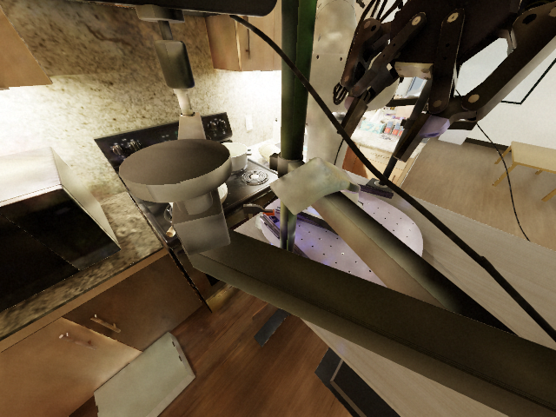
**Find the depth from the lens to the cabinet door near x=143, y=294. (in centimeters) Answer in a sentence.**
Relative to the camera, the cabinet door near x=143, y=294 sits at a depth of 89.8 cm.

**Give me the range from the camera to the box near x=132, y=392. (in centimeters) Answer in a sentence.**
The distance between the lens and the box near x=132, y=392 is 95.5 cm.

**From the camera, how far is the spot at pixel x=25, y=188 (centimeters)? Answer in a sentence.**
The camera sees the spot at pixel x=25, y=188 at a depth of 55.9 cm.

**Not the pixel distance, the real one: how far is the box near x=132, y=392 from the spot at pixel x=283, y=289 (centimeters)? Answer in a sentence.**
The real-world distance between the box near x=132, y=392 and the spot at pixel x=283, y=289 is approximately 151.5 cm.

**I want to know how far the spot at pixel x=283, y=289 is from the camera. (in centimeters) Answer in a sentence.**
The spot at pixel x=283, y=289 has a depth from the camera of 7.5 cm.

